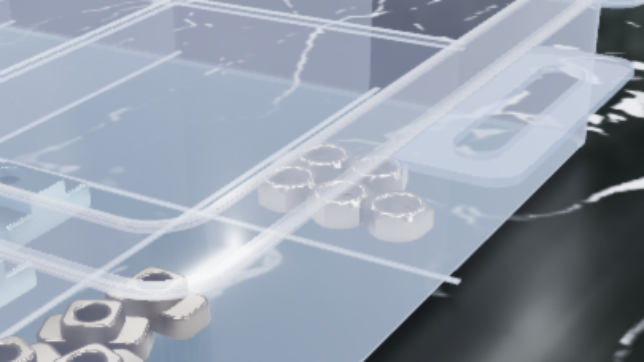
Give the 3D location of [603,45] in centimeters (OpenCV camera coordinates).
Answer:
(6.4, -3.1, 28.5)

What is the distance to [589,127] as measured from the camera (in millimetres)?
242

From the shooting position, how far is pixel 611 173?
223mm

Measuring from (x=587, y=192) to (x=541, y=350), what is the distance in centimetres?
5.1

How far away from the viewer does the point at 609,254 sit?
0.644 ft

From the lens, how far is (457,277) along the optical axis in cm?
19.1

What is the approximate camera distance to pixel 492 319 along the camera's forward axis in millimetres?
180

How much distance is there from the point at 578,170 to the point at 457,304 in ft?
0.171

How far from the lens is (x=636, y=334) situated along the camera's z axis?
175 mm

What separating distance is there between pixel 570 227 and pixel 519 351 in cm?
3.9

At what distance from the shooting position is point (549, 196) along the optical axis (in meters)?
0.215

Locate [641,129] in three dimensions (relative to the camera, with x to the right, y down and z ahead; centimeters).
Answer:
(6.1, -1.0, 24.0)

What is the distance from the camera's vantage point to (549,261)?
0.639 ft

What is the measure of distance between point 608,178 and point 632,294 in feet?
0.132

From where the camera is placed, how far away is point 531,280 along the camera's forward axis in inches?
7.47

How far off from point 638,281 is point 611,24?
12.3 cm

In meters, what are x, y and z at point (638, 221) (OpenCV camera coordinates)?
(0.052, 0.007, 0.206)

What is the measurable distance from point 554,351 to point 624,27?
0.468 feet
